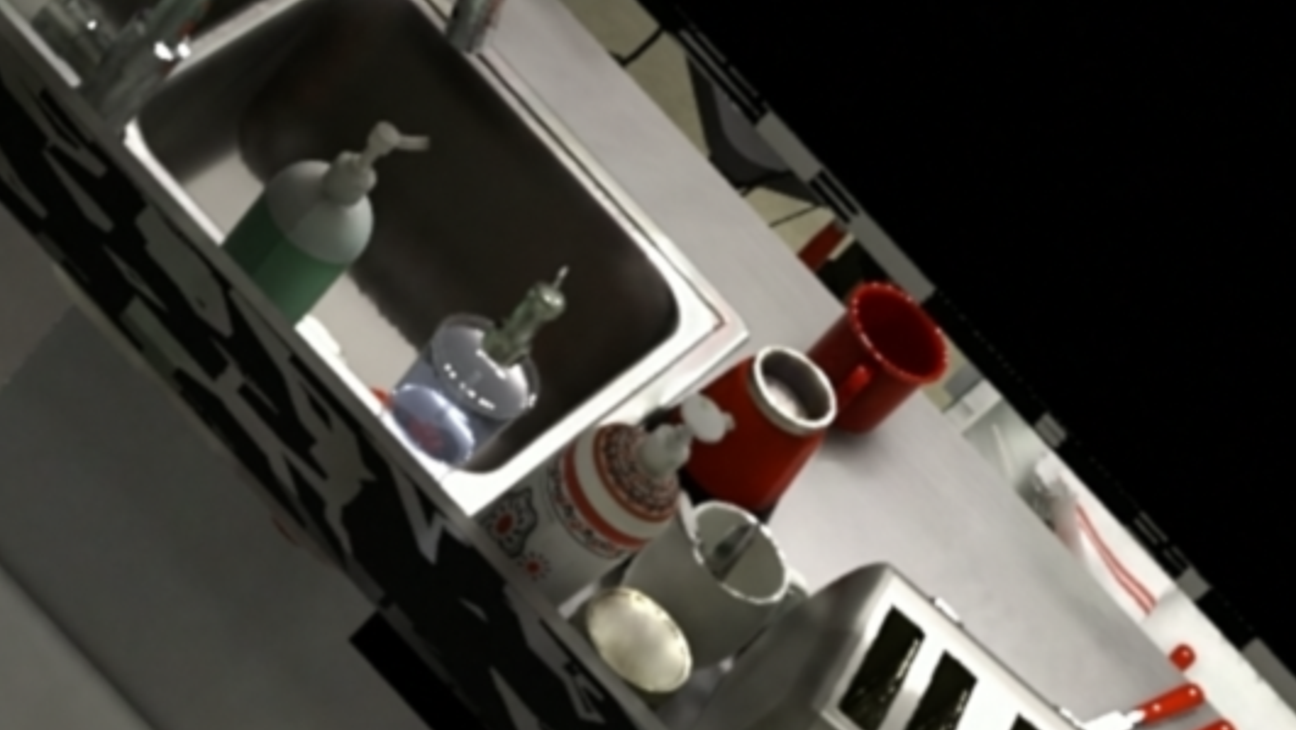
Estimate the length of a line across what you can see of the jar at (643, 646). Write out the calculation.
Physical size ≈ 8.7 cm
Edges: (594, 593), (680, 686)
Size in the image = √((680 − 594)² + (686 − 593)²) = 127 px
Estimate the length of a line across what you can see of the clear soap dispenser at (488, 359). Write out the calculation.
Physical size ≈ 8.7 cm
Edges: (450, 315), (531, 409)
Size in the image = √((531 − 450)² + (409 − 315)²) = 124 px
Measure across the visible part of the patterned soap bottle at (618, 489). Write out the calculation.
Physical size ≈ 8.5 cm
Edges: (580, 437), (654, 538)
Size in the image = √((654 − 580)² + (538 − 437)²) = 125 px
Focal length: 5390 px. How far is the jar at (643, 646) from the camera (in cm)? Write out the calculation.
Distance = focal length × physical size / size in the image = 5390 × 8.7 / 127 = 369.2 cm
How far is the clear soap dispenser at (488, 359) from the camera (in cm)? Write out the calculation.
Distance = focal length × physical size / size in the image = 5390 × 8.7 / 124 = 378.2 cm
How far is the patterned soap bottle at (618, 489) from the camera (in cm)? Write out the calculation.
Distance = focal length × physical size / size in the image = 5390 × 8.5 / 125 = 366.5 cm
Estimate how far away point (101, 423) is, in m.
4.581
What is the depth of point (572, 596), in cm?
373.8
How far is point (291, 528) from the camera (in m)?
3.951
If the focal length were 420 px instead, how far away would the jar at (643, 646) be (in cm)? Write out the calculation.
Distance = focal length × physical size / size in the image = 420 × 8.7 / 127 = 28.8 cm
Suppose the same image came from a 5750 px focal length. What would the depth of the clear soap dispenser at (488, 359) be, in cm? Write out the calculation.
Distance = focal length × physical size / size in the image = 5750 × 8.7 / 124 = 403.4 cm
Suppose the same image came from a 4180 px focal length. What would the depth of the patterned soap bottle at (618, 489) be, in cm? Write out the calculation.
Distance = focal length × physical size / size in the image = 4180 × 8.5 / 125 = 284.2 cm
